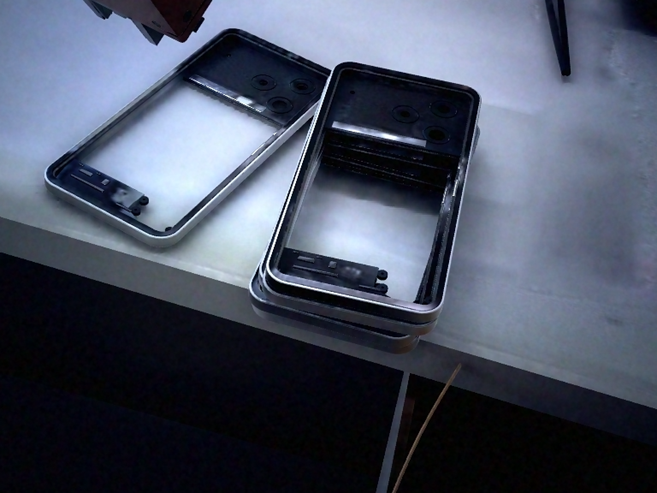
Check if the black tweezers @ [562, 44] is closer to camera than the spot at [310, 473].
Yes
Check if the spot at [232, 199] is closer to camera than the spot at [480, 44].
Yes
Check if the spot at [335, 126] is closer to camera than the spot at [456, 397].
Yes
